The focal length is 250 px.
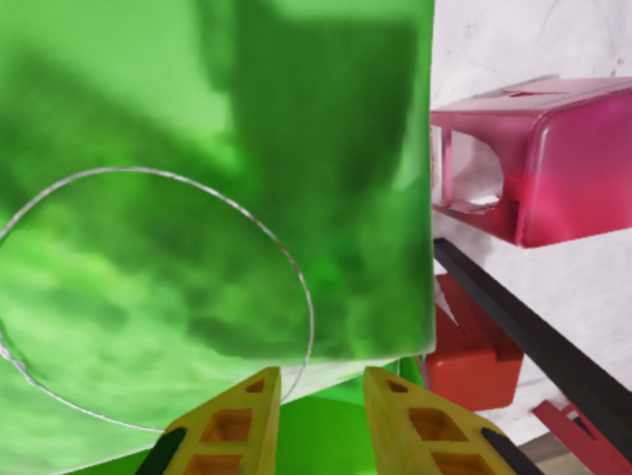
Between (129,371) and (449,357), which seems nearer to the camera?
(129,371)

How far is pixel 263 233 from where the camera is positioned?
0.310 ft

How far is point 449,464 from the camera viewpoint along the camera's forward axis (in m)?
0.061

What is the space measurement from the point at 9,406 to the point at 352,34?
24.5 cm

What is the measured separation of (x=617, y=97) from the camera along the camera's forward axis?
13.14 inches

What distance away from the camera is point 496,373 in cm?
57.4

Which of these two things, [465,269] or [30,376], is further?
[465,269]

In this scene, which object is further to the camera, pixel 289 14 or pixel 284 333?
pixel 284 333

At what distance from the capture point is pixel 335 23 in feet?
0.220

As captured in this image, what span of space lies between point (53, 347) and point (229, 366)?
0.276ft

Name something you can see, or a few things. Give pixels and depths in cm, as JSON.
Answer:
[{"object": "pinkish-red plastic stool", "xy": [560, 159], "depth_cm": 36.1}]

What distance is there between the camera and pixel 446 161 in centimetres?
53.8

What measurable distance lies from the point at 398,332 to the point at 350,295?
0.035m

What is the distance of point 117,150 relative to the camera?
0.250 feet

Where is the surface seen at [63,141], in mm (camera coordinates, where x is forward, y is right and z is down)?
(73, -83, -31)

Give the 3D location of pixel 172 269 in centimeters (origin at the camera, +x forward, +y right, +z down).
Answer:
(9.8, -6.0, 1.3)

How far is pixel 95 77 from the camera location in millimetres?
67

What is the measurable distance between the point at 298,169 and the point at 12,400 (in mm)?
202
